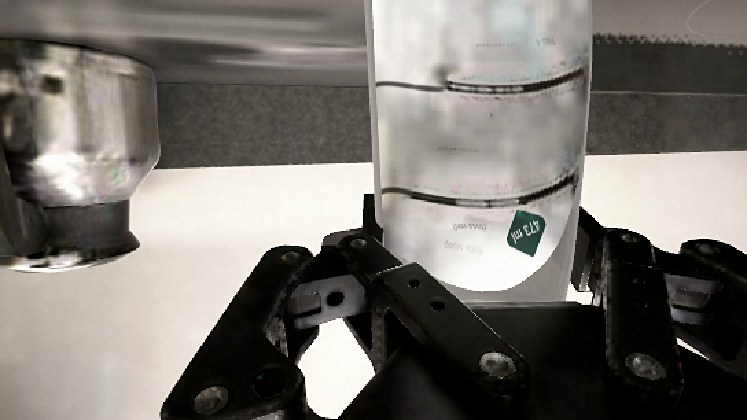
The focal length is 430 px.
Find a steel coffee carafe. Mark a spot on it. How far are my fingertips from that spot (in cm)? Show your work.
Where the fingertips would meet: at (459, 209), depth ≈ 17.5 cm
Steel coffee carafe: at (46, 151), depth ≈ 32.8 cm
Forward = object depth - fingertip depth = 32.8 - 17.5 = 15.3 cm
Right of the fingertips ≈ -28.7 cm
Down from the fingertips ≈ -4.0 cm
Distance = sqrt(forward^2 + right^2 + down^2) = sqrt(15.3^2 + (-28.7)^2 + (-4.0)^2) = 32.8 cm
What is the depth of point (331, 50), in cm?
38.2
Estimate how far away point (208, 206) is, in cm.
54.1
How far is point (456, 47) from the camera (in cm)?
12.3
